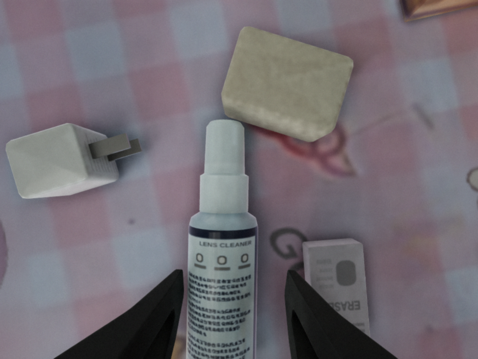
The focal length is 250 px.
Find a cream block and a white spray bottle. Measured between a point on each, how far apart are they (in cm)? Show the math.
Cream block: at (284, 91), depth ≈ 9.8 cm
White spray bottle: at (221, 276), depth ≈ 9.5 cm
Difference in the image plane ≈ 7.4 cm
Depth difference = 9.8 − 9.5 = 0.3 cm
Distance = √(difference in the image plane² + depth difference²) = √(7.4² + 0.3²) = 7.4 cm
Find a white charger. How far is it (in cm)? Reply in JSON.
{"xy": [75, 170], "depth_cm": 9.8}
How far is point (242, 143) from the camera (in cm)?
10.7
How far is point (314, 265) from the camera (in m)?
0.114
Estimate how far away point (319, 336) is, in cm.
6.6
